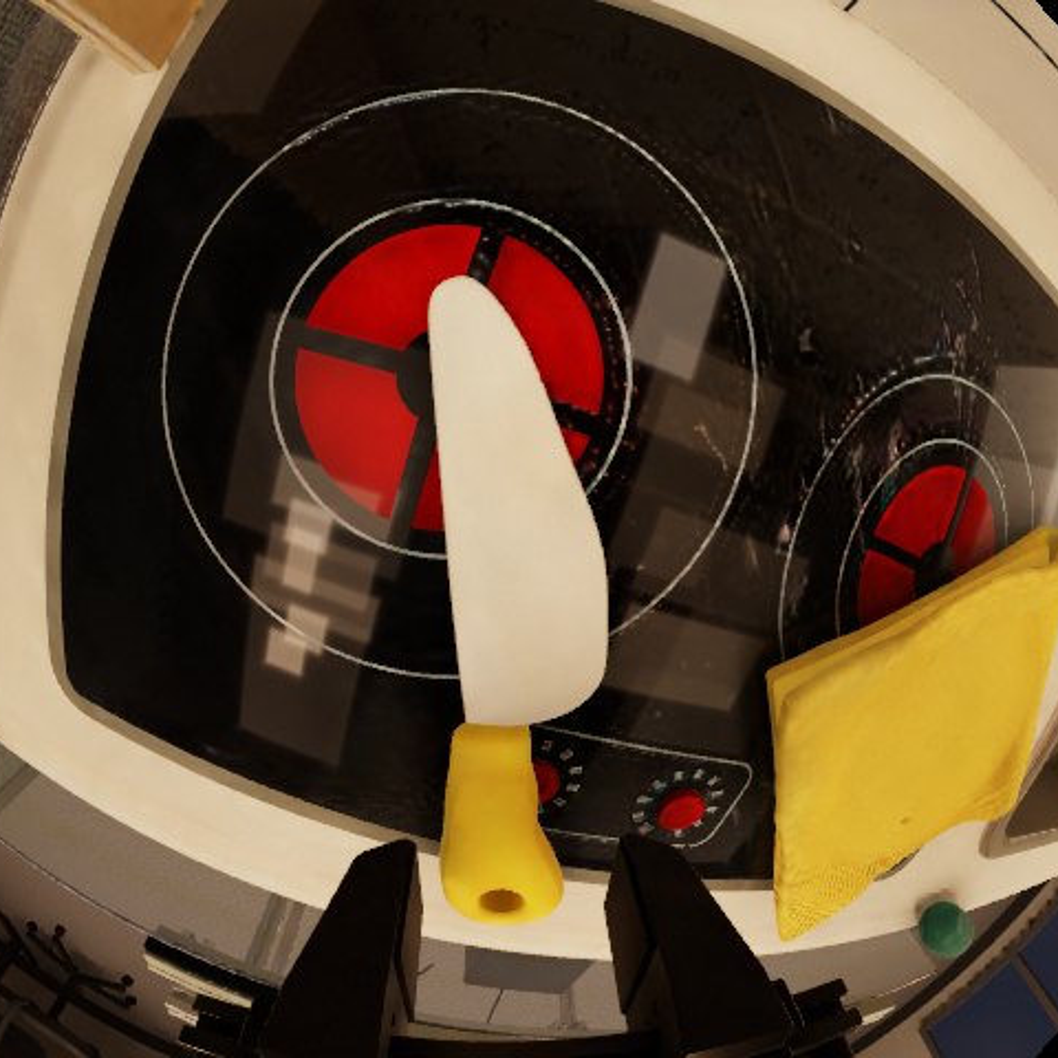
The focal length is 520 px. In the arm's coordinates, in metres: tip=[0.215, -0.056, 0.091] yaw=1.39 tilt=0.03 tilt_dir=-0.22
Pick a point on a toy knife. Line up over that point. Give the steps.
Toy knife: at (497, 395)
Where the gripper would land: (518, 859)
Error right in the picture ≈ -0.004 m
Error up in the picture ≈ 0.088 m
Picture right, in the arm's axes = (cos(yaw), sin(yaw)) = (cos(1.39), sin(1.39)) = (0.180, 0.984)
Picture up, in the arm's axes = (-sin(yaw), cos(yaw)) = (-0.984, 0.180)
Move = error right * picture right + error up * picture up = -0.004 * (0.180, 0.984) + 0.088 * (-0.984, 0.180) = (-0.087, 0.012) m
New position = tip + move = (0.215, -0.056) + (-0.087, 0.012) = (0.128, -0.044) m
Length of the move = sqrt((-0.087)^2 + 0.012^2) = 0.088 m
Lined up already (within 0.02 m)? 0.088 >= 0.02, so no
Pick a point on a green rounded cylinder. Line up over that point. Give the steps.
Green rounded cylinder: at (940, 918)
Where the gripper would land: (518, 859)
Error right in the picture ≈ 0.187 m
Error up in the picture ≈ -0.105 m
Picture right, in the arm's axes = (cos(yaw), sin(yaw)) = (cos(1.39), sin(1.39)) = (0.180, 0.984)
Picture up, in the arm's axes = (-sin(yaw), cos(yaw)) = (-0.984, 0.180)
Move = error right * picture right + error up * picture up = 0.187 * (0.180, 0.984) + (-0.105) * (-0.984, 0.180) = (0.137, 0.165) m
New position = tip + move = (0.215, -0.056) + (0.137, 0.165) = (0.352, 0.109) m
Length of the move = sqrt(0.137^2 + 0.165^2) = 0.214 m
Lined up already (within 0.02 m)? 0.214 >= 0.02, so no
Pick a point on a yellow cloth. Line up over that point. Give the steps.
Yellow cloth: at (856, 799)
Where the gripper would land: (518, 859)
Error right in the picture ≈ 0.087 m
Error up in the picture ≈ -0.002 m
Picture right, in the arm's axes = (cos(yaw), sin(yaw)) = (cos(1.39), sin(1.39)) = (0.180, 0.984)
Picture up, in the arm's axes = (-sin(yaw), cos(yaw)) = (-0.984, 0.180)
Move = error right * picture right + error up * picture up = 0.087 * (0.180, 0.984) + (-0.002) * (-0.984, 0.180) = (0.018, 0.085) m
New position = tip + move = (0.215, -0.056) + (0.018, 0.085) = (0.233, 0.029) m
Length of the move = sqrt(0.018^2 + 0.085^2) = 0.087 m
Lined up already (within 0.02 m)? 0.087 >= 0.02, so no
